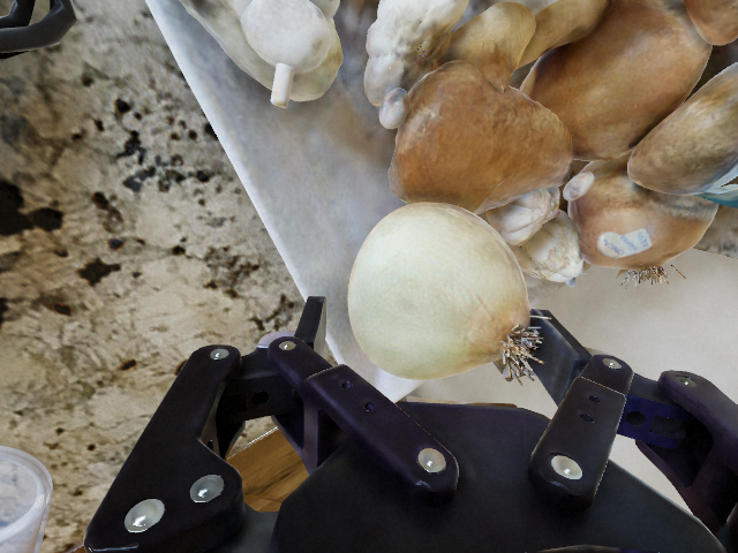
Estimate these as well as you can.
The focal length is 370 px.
**depth of the onion located at [431, 283]
I need it in mm.**
144 millimeters

**What's the depth to the spot at [331, 194] (mm)?**
199 millimeters

**Give the depth of the garlic bulb located at [393, 44] relative to the camera. I need it in mm.**
146 millimeters

**Depth of the spot at [439, 440] from the viewer (mm)?**
84 millimeters

**Can you estimate how far the tan vegetable located at [519, 42] is from the spot at [332, 29] (mm)?**
81 millimeters

